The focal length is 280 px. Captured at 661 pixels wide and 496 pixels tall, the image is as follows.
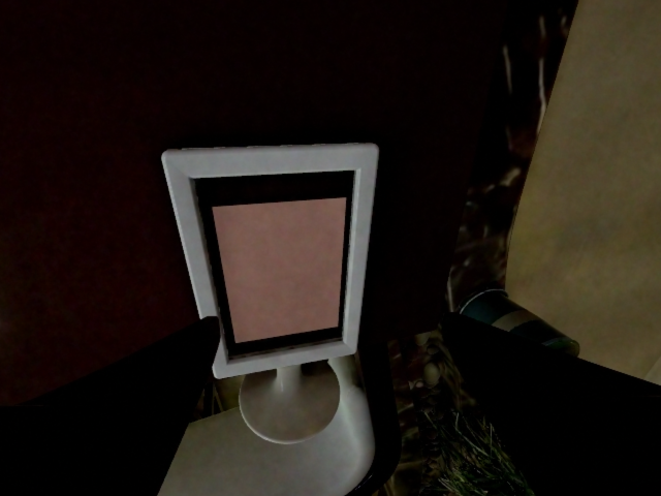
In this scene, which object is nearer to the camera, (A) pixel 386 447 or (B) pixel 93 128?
(B) pixel 93 128

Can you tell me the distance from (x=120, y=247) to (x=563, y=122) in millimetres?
1446

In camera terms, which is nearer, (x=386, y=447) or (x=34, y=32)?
(x=34, y=32)

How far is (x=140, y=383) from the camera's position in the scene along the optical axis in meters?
0.060

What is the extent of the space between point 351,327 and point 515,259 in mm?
1459

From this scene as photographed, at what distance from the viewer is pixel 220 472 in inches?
17.73

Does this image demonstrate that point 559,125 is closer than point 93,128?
No

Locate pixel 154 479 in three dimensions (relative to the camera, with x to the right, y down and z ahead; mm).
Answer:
(-44, 58, 65)

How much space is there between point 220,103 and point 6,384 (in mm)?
238

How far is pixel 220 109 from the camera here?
13.6 cm

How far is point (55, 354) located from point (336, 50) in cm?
25.7

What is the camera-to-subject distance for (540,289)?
1566 millimetres

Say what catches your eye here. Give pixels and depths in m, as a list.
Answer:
- spider plant (503, 483): 1.363 m
- white sign holder (309, 214): 0.171 m

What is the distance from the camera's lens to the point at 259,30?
0.127 metres

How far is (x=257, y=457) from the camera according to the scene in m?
0.461

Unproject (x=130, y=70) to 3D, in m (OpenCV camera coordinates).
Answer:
(-0.092, -0.081, 0.118)

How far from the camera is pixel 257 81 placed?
0.445ft

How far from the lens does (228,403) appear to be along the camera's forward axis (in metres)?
1.349
